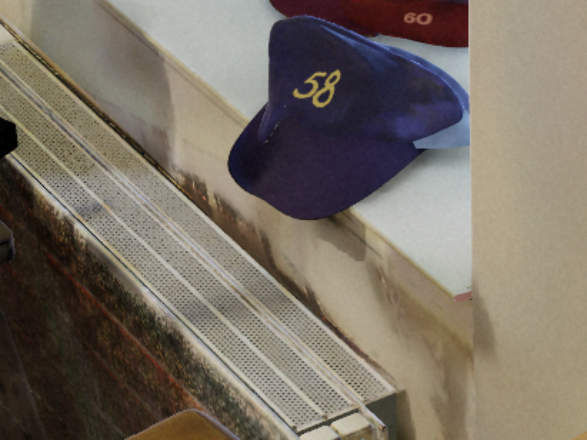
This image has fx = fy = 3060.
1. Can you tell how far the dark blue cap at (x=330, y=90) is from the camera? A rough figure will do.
approx. 275 centimetres
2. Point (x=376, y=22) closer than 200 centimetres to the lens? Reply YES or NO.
NO
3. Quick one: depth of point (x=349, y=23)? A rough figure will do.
approx. 296 centimetres
